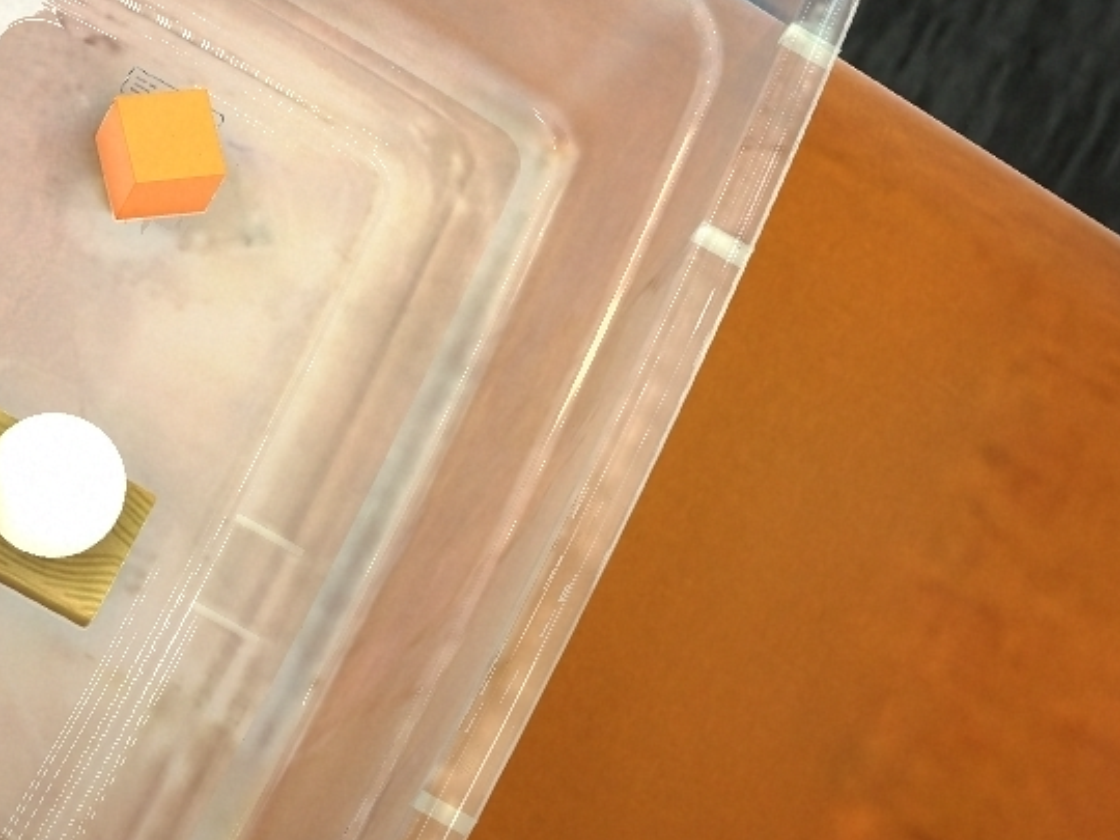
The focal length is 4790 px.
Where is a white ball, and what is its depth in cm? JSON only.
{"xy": [69, 459], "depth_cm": 118.4}
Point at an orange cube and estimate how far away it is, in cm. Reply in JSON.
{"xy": [181, 135], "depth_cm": 125.2}
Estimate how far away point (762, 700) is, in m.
1.269
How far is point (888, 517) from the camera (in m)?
1.304
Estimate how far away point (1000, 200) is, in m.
1.401
